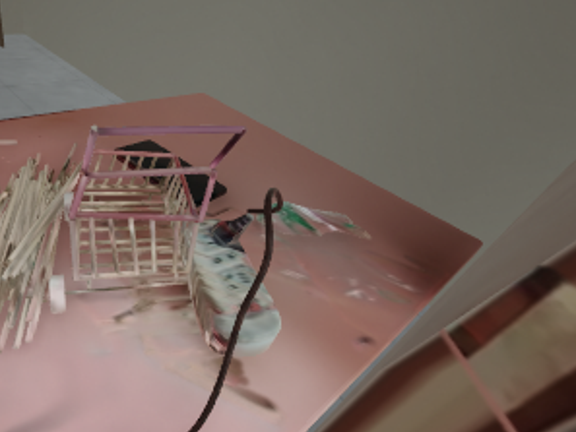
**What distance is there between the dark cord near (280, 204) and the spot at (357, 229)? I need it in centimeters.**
20 cm

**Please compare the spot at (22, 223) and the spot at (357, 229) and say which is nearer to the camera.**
the spot at (22, 223)

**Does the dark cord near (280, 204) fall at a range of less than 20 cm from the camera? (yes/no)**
no

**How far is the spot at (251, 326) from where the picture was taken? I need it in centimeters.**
26 cm

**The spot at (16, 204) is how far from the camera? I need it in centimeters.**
31 cm

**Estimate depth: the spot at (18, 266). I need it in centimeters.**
25 cm

